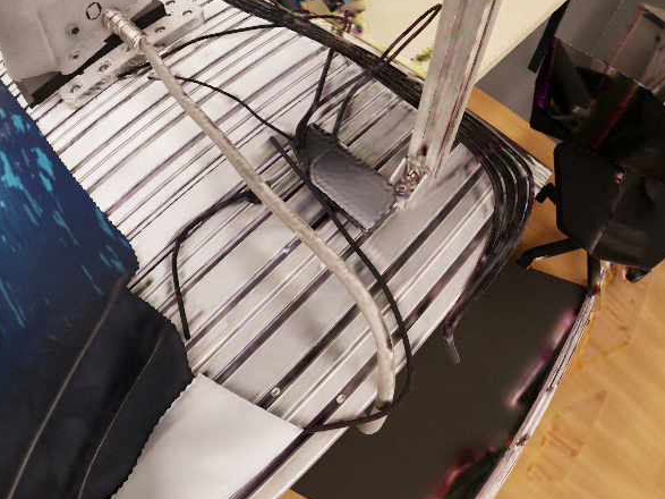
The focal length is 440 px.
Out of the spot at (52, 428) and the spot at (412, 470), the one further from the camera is the spot at (412, 470).
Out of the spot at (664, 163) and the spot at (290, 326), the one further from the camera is the spot at (664, 163).
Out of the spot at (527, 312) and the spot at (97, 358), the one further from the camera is the spot at (527, 312).
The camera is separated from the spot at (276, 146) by 411 mm.
